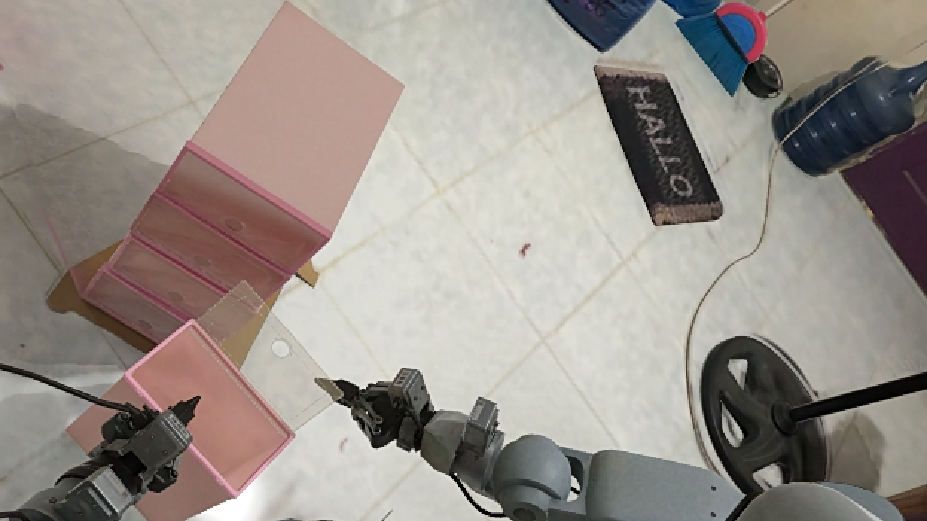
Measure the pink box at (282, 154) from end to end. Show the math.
Actual span: about 31.7 cm
Endpoints: (228, 236), (352, 49)
Apparent span = sqrt((352 - 228)^2 + (236 - 49)^2) = 224 px
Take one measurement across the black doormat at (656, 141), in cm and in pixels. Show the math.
Actual span: about 48.0 cm
Endpoints: (626, 69), (691, 223)
Apparent span = sqrt((691 - 626)^2 + (223 - 69)^2) = 167 px
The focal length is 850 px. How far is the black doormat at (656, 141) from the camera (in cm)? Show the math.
Depth = focal length * actual span / apparent span = 850 * 48.0 / 167 = 244.3 cm
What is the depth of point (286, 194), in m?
1.035
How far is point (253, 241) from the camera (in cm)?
109.4
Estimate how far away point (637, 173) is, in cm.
228.0
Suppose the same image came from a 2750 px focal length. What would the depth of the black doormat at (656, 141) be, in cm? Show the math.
Depth = focal length * actual span / apparent span = 2750 * 48.0 / 167 = 790.4 cm
